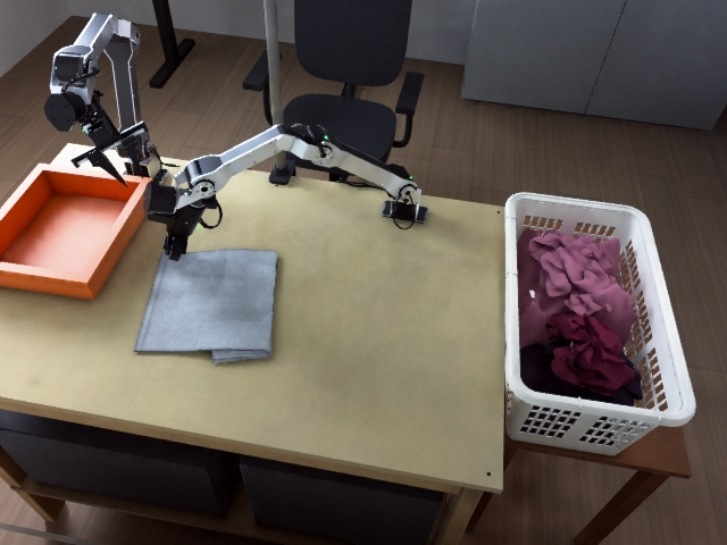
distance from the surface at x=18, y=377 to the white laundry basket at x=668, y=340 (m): 1.31
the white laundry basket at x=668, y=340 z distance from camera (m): 1.22
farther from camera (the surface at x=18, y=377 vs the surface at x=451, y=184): surface at x=451, y=184
